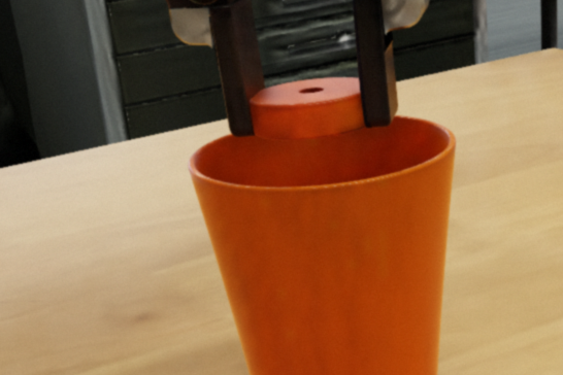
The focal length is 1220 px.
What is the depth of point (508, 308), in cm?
44.8
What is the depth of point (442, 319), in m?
0.443
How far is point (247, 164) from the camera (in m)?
0.385
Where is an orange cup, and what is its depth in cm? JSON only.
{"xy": [367, 212], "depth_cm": 32.8}
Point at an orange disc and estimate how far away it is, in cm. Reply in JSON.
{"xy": [278, 112], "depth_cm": 33.7}
